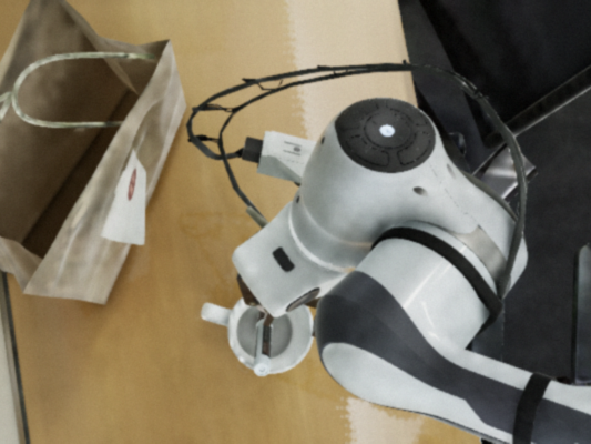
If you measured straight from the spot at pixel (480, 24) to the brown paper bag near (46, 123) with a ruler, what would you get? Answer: Roughly 30.9 inches
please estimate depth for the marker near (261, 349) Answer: Roughly 41.6 inches
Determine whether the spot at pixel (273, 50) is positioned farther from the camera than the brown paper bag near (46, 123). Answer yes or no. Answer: Yes
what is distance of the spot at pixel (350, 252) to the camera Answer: Roughly 29.6 inches
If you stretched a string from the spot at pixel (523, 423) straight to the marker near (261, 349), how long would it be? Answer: Roughly 19.0 inches
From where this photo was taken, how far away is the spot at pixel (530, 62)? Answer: Roughly 51.4 inches
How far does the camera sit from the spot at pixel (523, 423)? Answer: Roughly 23.9 inches
